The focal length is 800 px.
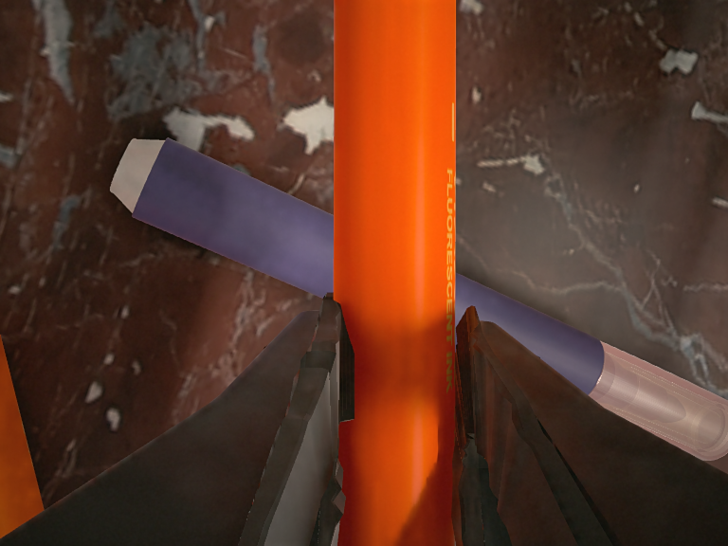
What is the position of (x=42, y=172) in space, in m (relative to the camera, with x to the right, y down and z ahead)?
(-0.058, -0.018, 0.143)

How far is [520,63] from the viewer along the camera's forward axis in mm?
164

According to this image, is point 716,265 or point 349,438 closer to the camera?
point 349,438

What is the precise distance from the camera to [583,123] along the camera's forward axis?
168 millimetres

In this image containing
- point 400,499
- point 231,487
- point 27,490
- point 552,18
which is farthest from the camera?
point 552,18

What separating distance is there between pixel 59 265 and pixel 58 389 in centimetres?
2.3

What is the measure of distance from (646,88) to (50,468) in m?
0.143

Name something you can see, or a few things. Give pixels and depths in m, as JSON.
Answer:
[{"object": "purple pen", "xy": [252, 208], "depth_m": 0.138}]

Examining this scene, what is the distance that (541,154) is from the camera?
166mm

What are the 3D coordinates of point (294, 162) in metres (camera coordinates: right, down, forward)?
(-0.013, -0.021, 0.154)

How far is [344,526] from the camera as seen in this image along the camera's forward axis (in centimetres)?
9.4

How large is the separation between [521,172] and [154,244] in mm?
75

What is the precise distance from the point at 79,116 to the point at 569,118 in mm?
97

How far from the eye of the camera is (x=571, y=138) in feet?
0.550

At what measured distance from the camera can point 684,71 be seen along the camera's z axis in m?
0.173

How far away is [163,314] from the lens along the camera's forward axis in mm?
150

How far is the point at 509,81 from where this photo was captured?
0.536 ft

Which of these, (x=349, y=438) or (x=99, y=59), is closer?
(x=349, y=438)
